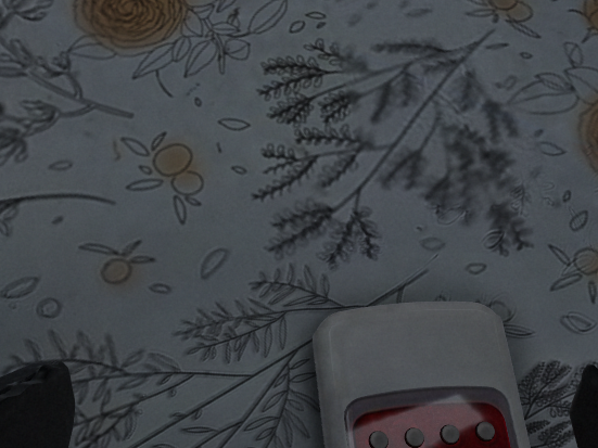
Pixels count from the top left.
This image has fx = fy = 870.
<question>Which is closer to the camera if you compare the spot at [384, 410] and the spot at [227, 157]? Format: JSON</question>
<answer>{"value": "spot at [384, 410]"}</answer>
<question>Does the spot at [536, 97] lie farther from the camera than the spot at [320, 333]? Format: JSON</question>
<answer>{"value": true}</answer>
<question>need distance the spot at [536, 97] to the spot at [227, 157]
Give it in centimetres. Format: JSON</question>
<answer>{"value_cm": 11}</answer>
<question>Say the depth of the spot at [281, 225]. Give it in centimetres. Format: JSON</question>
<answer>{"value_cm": 27}</answer>
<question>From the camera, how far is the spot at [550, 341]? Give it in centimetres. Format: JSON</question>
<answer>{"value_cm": 26}</answer>
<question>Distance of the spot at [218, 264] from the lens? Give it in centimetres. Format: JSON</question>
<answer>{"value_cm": 27}</answer>
